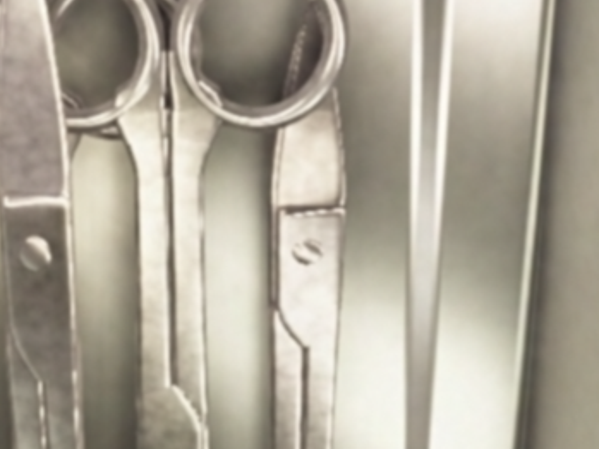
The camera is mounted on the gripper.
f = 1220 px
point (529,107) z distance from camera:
0.21 meters
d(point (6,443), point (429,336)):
0.08 meters
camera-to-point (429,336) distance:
0.22 meters
